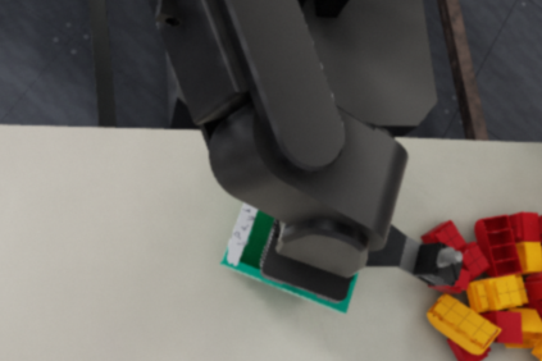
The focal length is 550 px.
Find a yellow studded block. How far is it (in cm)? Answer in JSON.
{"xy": [501, 288], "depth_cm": 56.3}
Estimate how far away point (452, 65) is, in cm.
146.8
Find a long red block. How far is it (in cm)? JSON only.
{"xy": [487, 237], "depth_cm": 58.4}
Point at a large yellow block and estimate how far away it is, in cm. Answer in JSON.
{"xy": [464, 332], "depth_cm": 54.0}
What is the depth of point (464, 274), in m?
0.559
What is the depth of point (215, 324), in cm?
52.8
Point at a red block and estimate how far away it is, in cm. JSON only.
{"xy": [537, 287], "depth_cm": 57.0}
